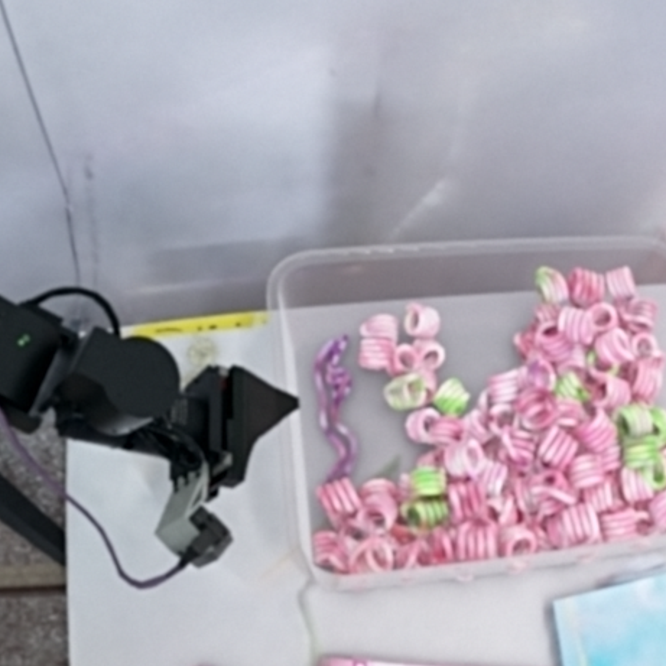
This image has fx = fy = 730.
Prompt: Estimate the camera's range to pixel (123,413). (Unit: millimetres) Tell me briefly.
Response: The z-distance from the camera to pixel (123,413) is 445mm.

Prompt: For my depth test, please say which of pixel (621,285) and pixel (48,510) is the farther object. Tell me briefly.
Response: As for pixel (621,285) and pixel (48,510), the farther away is pixel (48,510).

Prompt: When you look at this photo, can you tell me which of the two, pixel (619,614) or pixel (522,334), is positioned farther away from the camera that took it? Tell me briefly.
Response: In this photo, of pixel (619,614) and pixel (522,334), the more distant one is pixel (522,334).

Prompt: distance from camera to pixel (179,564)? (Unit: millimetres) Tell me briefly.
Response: The range from the camera to pixel (179,564) is 493mm.

